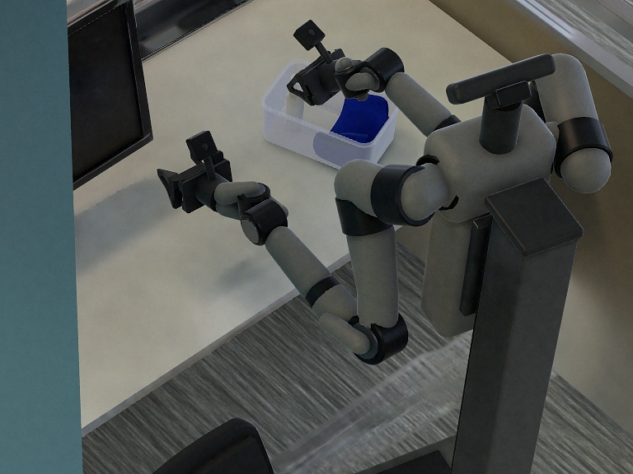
Query: If you measured from the camera, would point (x=50, y=380) or point (x=242, y=147) be closer?
1: point (x=50, y=380)
2: point (x=242, y=147)
Result: 1
Query: If you measured from the camera, would point (x=153, y=359) or point (x=354, y=376) be closer?
1: point (x=354, y=376)
2: point (x=153, y=359)
Result: 2
Query: If you measured from the camera, would point (x=395, y=452) or point (x=546, y=118) be closer?
1: point (x=395, y=452)
2: point (x=546, y=118)
Result: 2
Query: Where along the depth axis is point (x=629, y=313), counting from the camera?
1: 465 centimeters
2: 253 centimeters
Result: 1
